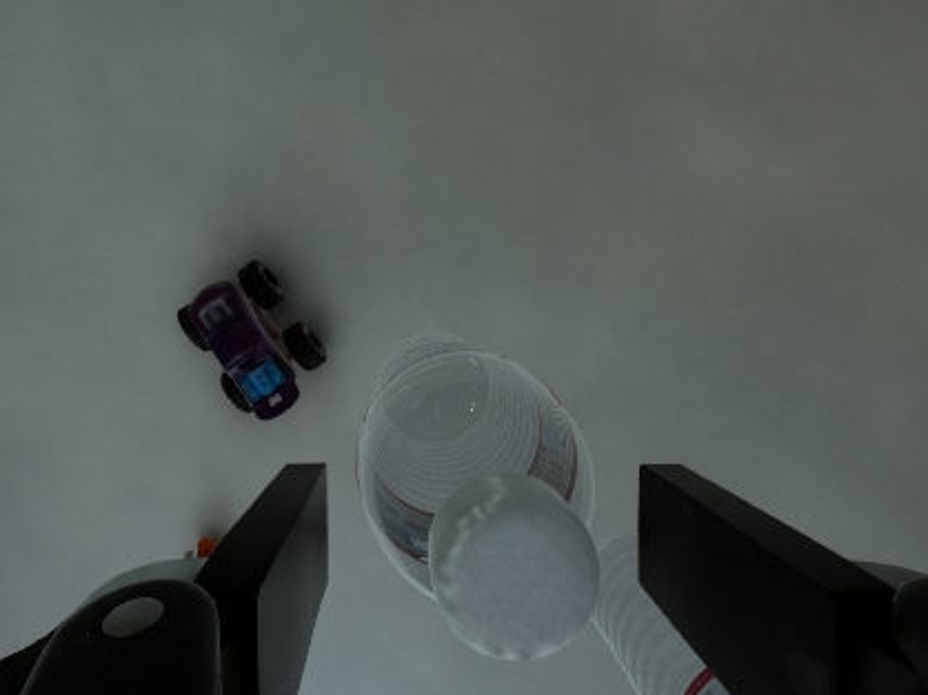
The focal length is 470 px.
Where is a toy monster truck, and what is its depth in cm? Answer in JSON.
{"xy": [216, 323], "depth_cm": 22.6}
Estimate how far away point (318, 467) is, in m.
0.078
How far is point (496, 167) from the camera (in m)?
0.269
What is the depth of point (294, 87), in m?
0.268
